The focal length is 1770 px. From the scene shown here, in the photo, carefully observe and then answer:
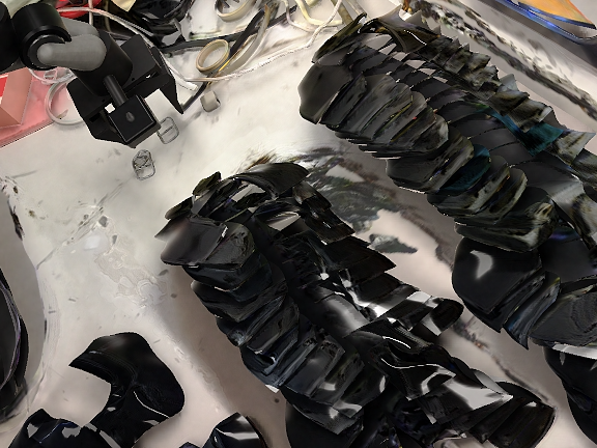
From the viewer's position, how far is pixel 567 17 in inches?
63.96

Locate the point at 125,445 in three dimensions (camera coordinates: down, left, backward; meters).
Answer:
(0.222, 0.173, -1.774)

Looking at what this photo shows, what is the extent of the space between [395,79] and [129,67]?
0.996 ft

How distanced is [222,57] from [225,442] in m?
0.52

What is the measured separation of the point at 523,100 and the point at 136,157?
1.676 feet

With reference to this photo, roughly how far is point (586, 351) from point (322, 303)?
0.30m

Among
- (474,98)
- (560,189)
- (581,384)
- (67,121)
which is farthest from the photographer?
(67,121)

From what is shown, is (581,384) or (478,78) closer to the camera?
(581,384)

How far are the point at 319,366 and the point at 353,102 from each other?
286mm

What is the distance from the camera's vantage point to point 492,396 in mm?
1593

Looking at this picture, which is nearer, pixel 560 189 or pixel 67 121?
pixel 560 189

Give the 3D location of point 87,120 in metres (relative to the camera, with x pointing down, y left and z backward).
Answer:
(-0.113, 0.231, -1.929)

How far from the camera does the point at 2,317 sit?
1.93 m

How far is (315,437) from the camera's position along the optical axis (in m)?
1.63

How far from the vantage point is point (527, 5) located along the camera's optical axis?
5.440 ft

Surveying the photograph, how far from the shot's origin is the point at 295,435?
1652 mm

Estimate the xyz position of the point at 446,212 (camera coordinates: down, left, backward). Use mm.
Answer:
(-11, -138, -1653)

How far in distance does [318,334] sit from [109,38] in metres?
0.44

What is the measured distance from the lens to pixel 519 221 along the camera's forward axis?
161.3cm

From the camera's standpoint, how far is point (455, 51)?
1793 millimetres

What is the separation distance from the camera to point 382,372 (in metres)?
1.64

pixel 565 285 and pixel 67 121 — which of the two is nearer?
pixel 565 285

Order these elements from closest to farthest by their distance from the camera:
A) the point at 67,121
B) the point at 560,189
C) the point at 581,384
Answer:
1. the point at 581,384
2. the point at 560,189
3. the point at 67,121
